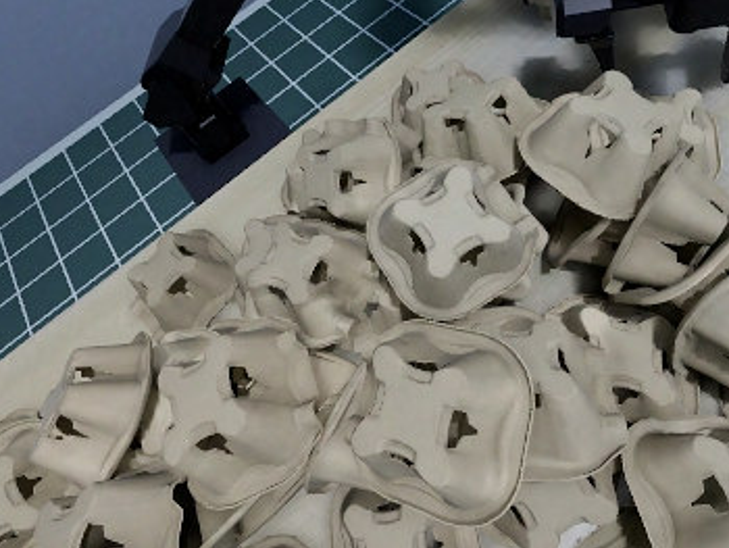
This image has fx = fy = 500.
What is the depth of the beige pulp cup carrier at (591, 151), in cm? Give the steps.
True span ≈ 8.7 cm
Opposite edges: (563, 195), (633, 88)
Apparent span = sqrt((633 - 563)^2 + (195 - 88)^2) = 128 px
Distance from the camera = focal length * true span / apparent span = 500 * 8.7 / 128 = 34.0 cm
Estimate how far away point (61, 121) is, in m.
1.188
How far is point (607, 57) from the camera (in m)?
0.417
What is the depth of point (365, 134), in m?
0.424
